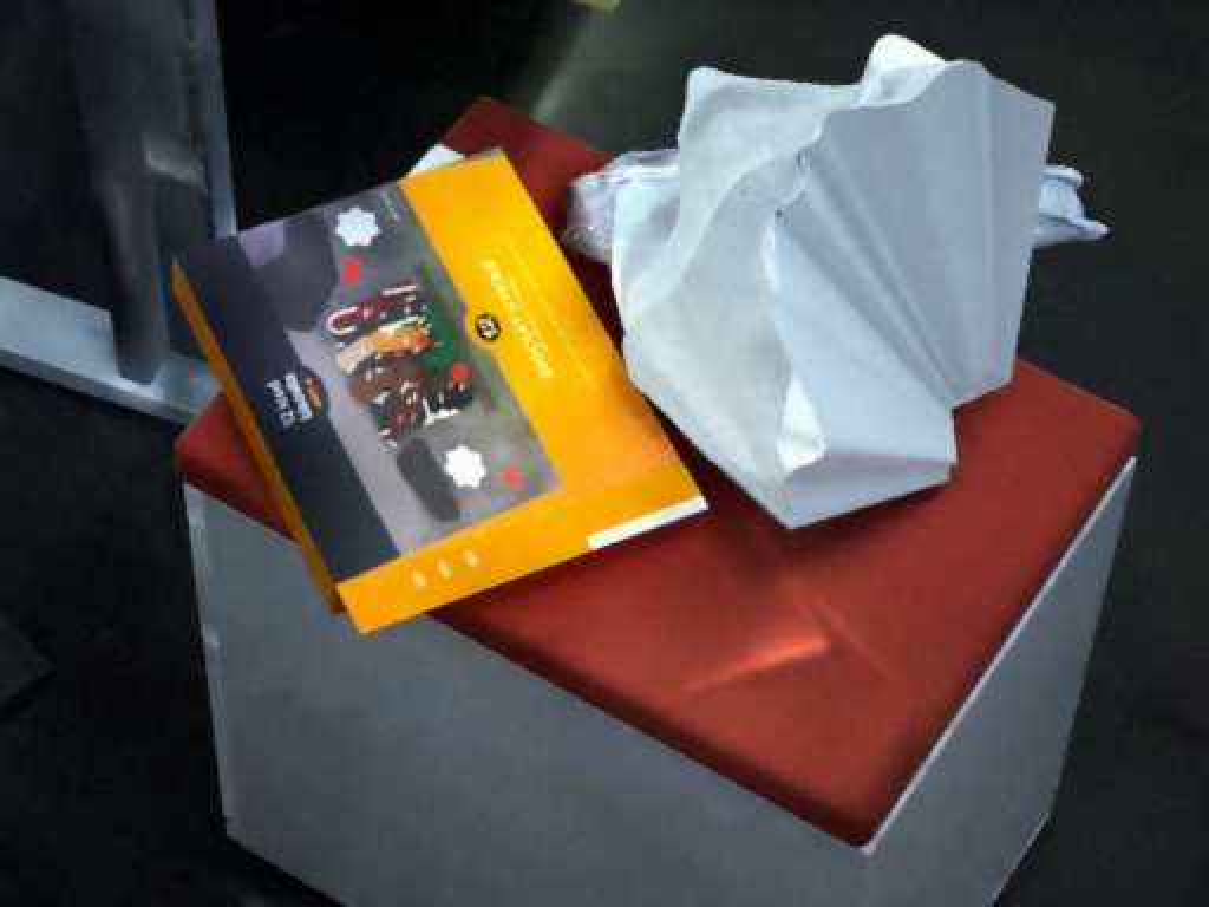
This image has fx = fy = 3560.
[request] Grasp planning: width of the orange food box at (433,353)? Roughly is fine.
[reply] 0.3 meters
[request] Estimate the true distance between the orange food box at (433,353) and the white bag at (844,381). Roughly is fine.
[reply] 0.3 meters
